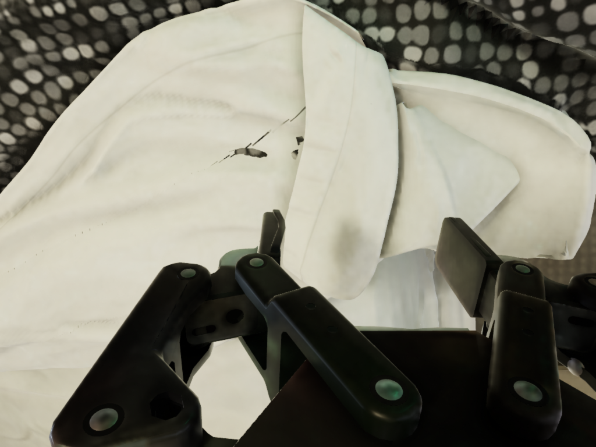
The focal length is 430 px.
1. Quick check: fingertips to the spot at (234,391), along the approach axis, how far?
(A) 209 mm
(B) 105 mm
(B)
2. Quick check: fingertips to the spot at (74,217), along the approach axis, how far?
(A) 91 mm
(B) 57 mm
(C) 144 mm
(A)
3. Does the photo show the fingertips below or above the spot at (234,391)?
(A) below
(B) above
(B)
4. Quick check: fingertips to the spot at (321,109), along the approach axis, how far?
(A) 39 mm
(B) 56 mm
(B)
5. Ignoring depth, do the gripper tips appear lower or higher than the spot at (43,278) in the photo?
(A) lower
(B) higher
(B)
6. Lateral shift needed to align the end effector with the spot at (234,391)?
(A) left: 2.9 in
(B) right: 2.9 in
(A)
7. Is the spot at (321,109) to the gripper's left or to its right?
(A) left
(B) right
(A)
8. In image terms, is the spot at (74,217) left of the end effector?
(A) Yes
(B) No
(A)
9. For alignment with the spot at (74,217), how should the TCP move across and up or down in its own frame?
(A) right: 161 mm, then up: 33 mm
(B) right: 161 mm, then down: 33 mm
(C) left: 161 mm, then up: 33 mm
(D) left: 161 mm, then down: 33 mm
(D)
